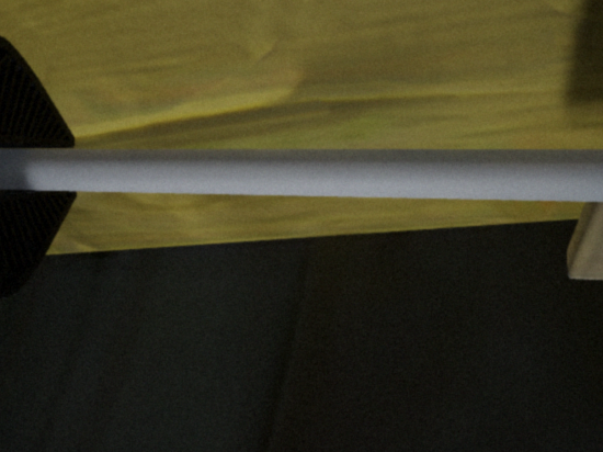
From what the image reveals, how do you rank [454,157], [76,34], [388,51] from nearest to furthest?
[454,157]
[388,51]
[76,34]

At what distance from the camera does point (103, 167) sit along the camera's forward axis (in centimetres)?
15.6

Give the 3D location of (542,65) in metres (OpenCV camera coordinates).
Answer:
(0.102, -0.068, 0.277)

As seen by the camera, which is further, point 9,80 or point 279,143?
point 279,143

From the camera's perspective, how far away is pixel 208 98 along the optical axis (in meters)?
0.33

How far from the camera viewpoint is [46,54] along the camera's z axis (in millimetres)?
322

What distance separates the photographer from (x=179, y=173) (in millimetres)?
152

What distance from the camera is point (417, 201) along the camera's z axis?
0.38 meters

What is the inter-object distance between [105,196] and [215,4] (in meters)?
0.20

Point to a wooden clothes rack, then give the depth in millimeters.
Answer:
[371, 170], 140 millimeters

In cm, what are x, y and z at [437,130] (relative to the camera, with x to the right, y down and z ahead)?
(6.8, -4.8, 32.4)

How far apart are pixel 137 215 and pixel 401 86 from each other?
0.760ft

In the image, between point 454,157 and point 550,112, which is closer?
point 454,157

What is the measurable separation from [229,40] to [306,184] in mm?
169

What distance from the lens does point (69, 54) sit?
31.9cm

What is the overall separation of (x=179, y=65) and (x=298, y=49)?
62 mm

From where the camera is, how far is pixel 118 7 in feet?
0.94

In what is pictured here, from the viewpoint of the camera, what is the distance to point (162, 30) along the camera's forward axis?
29.4 cm
